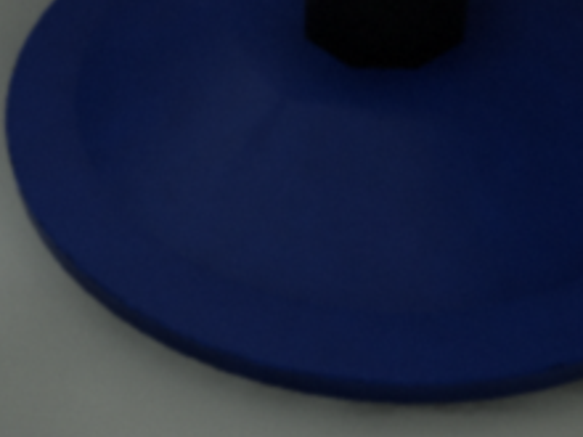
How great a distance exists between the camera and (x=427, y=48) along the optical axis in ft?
0.481

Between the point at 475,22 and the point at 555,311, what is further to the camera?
the point at 475,22

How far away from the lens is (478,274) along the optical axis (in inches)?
5.29

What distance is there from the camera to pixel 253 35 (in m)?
0.153

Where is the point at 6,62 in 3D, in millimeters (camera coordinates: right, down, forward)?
(-42, -23, 170)

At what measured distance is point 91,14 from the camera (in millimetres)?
171

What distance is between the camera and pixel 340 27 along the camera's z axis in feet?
0.476

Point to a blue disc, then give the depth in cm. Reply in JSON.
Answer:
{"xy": [266, 117], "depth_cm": 14.3}

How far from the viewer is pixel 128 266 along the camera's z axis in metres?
0.137

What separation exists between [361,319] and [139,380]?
25mm

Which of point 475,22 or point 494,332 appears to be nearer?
point 494,332

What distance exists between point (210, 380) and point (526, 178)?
0.043 meters

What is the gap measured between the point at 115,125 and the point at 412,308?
46 mm

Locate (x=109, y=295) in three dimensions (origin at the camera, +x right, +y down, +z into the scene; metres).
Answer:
(-0.021, 0.009, 0.134)

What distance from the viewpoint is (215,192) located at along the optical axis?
0.140 metres

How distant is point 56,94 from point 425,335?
0.061 m

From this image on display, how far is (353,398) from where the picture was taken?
0.128 m
